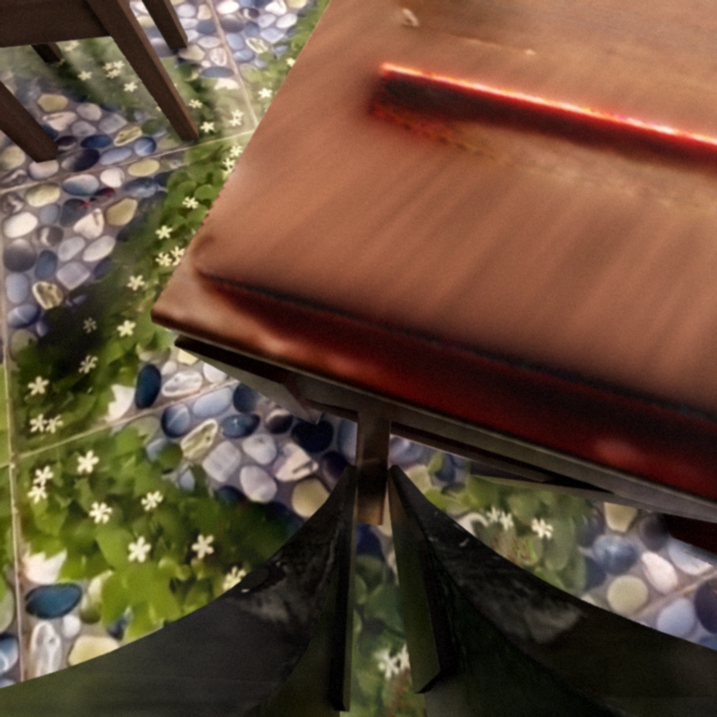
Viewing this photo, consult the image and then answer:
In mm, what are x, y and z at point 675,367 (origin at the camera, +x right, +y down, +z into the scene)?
(78, 2, 61)

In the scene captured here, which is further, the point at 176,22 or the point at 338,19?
the point at 176,22

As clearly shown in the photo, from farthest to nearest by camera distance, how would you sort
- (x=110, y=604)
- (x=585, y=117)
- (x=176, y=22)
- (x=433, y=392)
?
(x=176, y=22) > (x=110, y=604) > (x=585, y=117) > (x=433, y=392)

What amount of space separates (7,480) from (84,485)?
86 millimetres

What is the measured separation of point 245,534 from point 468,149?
35.8 centimetres

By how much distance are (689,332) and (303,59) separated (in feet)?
0.484

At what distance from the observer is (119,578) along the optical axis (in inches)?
10.12

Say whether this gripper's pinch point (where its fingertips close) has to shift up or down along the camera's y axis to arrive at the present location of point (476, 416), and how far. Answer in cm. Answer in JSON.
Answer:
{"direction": "up", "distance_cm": 3.5}

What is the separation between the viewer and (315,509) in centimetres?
27.8

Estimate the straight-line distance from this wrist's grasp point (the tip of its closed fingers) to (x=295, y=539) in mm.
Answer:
60

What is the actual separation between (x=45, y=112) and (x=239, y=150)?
0.330 meters

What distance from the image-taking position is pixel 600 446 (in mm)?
56

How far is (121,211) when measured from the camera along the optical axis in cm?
36.6

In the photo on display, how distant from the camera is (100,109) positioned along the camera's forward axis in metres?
0.412

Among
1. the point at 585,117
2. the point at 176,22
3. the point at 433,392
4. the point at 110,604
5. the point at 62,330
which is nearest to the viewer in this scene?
the point at 433,392

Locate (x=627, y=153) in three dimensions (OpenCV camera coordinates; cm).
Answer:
(8.7, -6.6, 7.9)

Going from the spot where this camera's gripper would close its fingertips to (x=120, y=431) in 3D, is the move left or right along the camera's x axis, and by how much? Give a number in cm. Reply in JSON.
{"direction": "left", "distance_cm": 28.7}

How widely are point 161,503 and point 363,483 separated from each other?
0.291m

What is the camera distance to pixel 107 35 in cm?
29.7

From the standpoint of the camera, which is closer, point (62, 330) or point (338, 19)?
point (338, 19)

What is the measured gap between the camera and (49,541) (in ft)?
0.862

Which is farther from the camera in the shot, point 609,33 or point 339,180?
point 609,33

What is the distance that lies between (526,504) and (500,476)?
0.357 feet

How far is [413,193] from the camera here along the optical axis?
0.074m

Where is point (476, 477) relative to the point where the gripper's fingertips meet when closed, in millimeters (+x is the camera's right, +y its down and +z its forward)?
(133, 91, 176)

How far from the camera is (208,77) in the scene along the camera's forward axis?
0.438 metres

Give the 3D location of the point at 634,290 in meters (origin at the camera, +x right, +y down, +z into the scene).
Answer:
(0.074, -0.018, 0.066)
